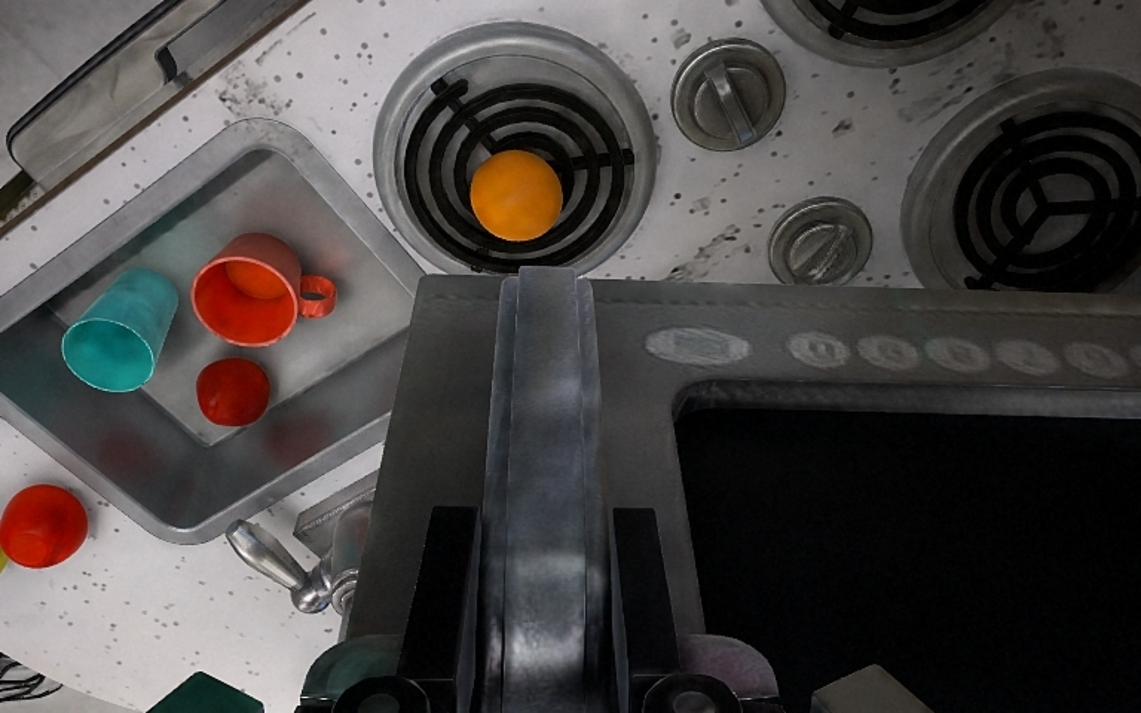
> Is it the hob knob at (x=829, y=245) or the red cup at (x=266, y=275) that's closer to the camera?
The hob knob.
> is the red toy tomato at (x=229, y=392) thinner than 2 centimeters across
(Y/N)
N.
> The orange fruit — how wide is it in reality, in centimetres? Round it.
4 centimeters.
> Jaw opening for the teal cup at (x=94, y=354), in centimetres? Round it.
5 centimeters.
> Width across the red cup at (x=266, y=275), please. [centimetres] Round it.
6 centimeters.
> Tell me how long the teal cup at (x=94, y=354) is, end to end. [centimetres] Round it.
8 centimeters.
